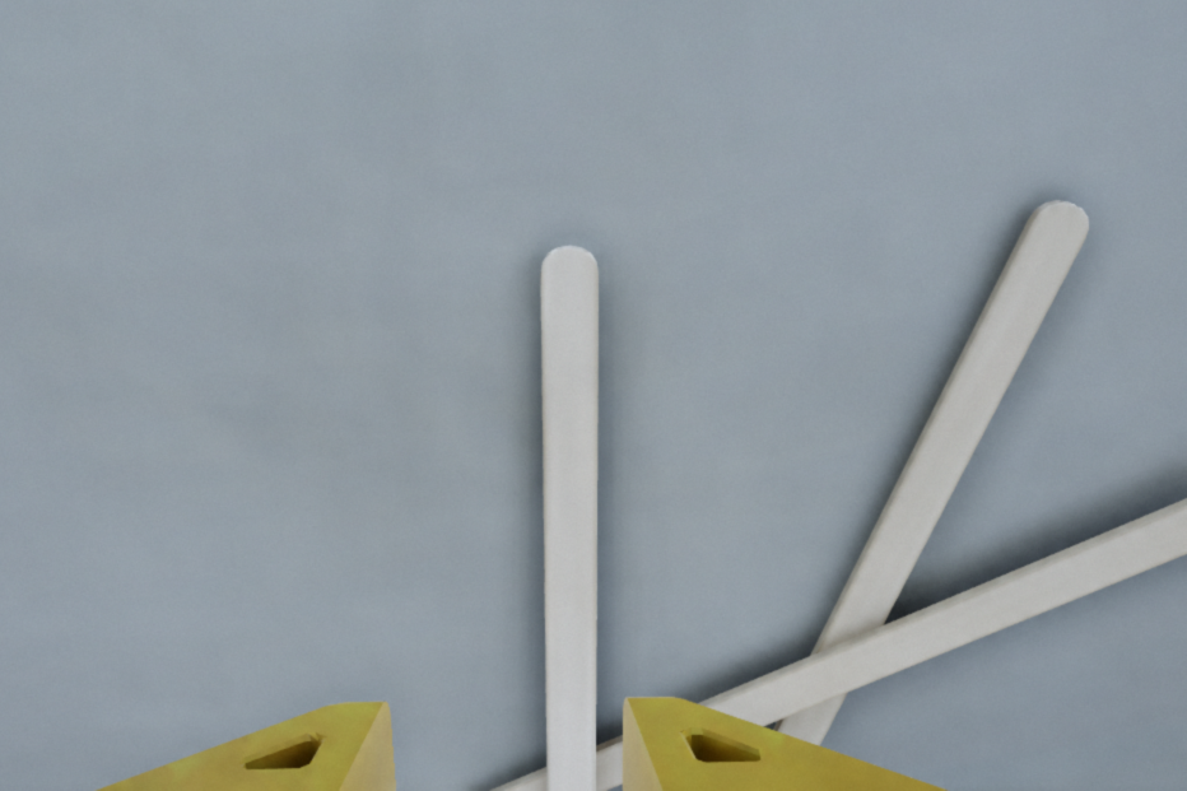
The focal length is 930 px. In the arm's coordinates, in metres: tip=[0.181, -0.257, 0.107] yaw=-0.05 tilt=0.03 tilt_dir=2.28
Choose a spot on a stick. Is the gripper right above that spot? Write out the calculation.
Stick: at (578, 759)
Going straight down, the gripper lands at: (512, 552)
Error right in the image ≈ 0.008 m
Error up in the image ≈ -0.029 m
Image right, in the arm's axes = (cos(yaw), sin(yaw)) = (cos(-0.05), sin(-0.05)) = (0.999, -0.050)
Image up, in the arm's axes = (-sin(yaw), cos(yaw)) = (0.050, 0.999)
Move = error right · image right + error up · image up = 0.008 · (0.999, -0.050) + (-0.029) · (0.050, 0.999) = (0.007, -0.029) m
Goal = tip + move = (0.181, -0.257) + (0.007, -0.029) = (0.188, -0.286) m
Distance to move = √(0.007² + (-0.029)²) = 0.030 m
Lined up (within 0.02 m)? 0.030 ≥ 0.02, so no
